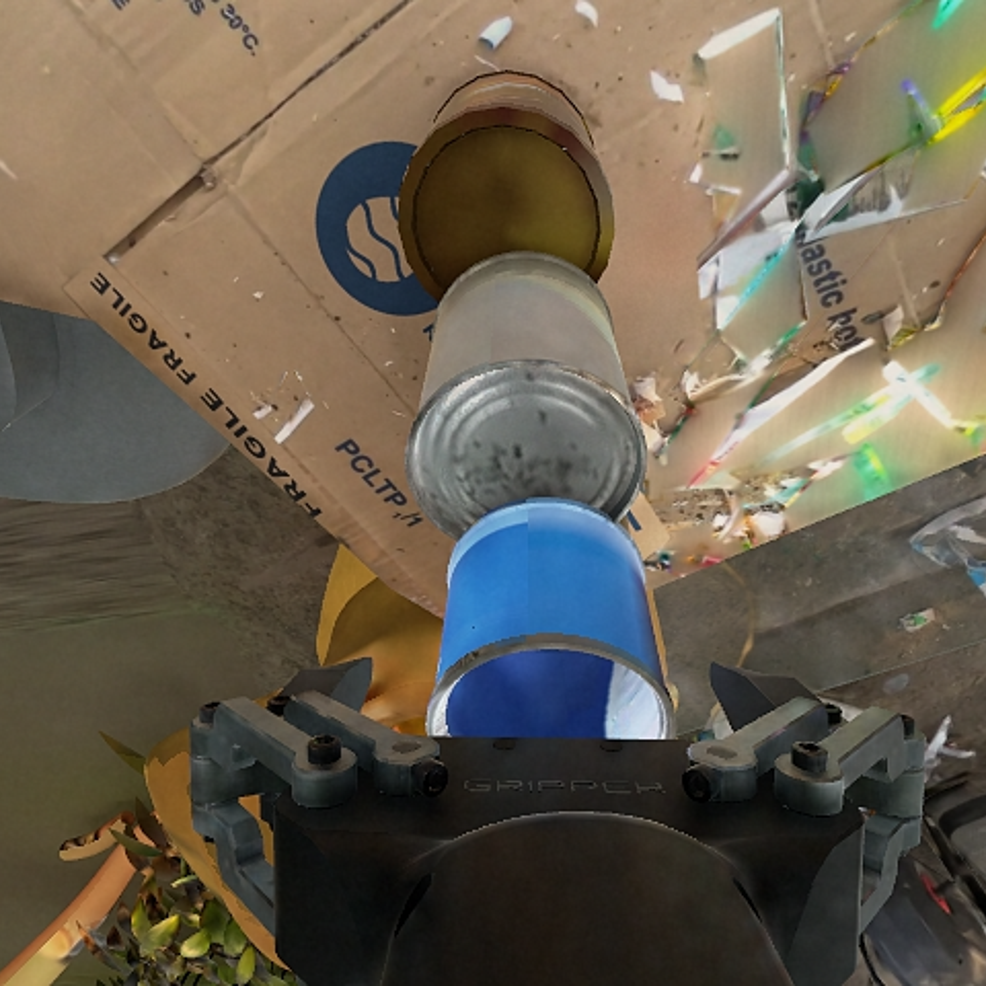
Q: Tell me the width of the bare grey can at (570, 405) in the real world. Use centimetres. Format: JSON
A: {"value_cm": 6.4}
Q: Is the brown can at (547, 173) farther from the camera than the bare grey can at (570, 405), or is it the other way around? Format: JSON
A: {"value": "brown can"}
Q: Find the distance between the bare grey can at (570, 405) and the brown can at (547, 173). Use centimetres. Format: JSON
A: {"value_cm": 10.7}
